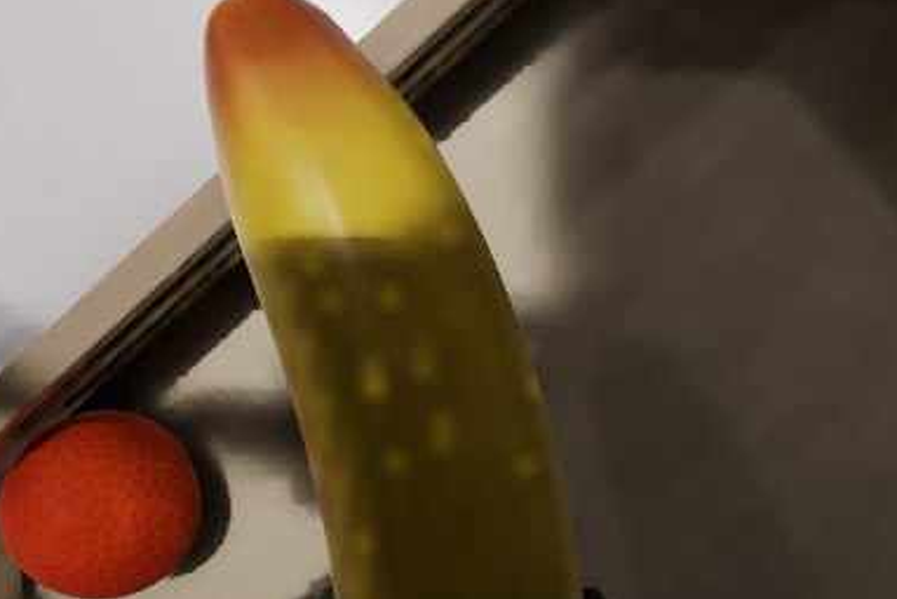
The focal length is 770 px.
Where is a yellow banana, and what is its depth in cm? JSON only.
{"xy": [477, 485], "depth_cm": 9.3}
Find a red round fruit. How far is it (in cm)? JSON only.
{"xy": [106, 489], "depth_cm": 16.6}
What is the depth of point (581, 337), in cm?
19.8
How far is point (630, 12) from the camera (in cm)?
19.1
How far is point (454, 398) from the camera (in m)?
0.093
